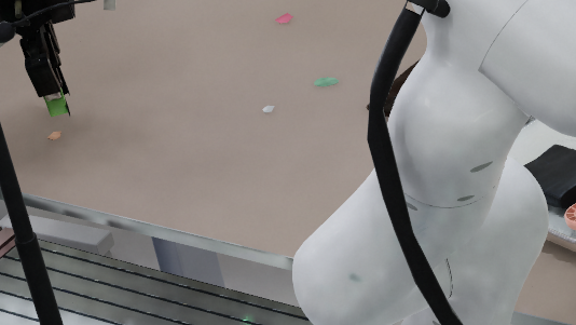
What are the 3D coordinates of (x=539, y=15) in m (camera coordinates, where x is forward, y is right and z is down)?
(2.666, 0.214, -0.125)

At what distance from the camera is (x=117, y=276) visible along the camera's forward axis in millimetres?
3710

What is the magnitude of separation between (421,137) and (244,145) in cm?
91.9

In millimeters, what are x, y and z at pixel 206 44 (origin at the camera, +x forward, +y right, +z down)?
(3835, -100, -144)

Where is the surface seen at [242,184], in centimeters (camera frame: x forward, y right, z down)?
(354.1, -5.2, 2.4)

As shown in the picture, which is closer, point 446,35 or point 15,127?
point 446,35

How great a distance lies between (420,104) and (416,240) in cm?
12.3

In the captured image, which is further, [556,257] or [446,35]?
[556,257]

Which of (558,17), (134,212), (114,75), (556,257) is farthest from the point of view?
(114,75)

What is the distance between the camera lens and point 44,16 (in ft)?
11.806

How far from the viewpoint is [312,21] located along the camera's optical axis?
382.5cm

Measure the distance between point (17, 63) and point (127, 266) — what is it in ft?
1.109

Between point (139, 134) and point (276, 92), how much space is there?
0.169 m

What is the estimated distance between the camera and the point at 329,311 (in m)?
2.906

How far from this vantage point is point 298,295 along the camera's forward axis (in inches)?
115.62

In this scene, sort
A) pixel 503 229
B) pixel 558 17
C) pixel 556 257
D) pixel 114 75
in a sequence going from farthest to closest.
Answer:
1. pixel 114 75
2. pixel 556 257
3. pixel 503 229
4. pixel 558 17

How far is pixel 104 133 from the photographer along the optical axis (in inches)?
145.97

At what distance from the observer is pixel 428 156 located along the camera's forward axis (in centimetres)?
271.4

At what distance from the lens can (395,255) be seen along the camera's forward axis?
9.367 feet

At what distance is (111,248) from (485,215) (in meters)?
2.396

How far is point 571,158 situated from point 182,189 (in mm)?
461

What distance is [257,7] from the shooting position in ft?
12.753

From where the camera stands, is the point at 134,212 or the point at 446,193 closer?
the point at 446,193
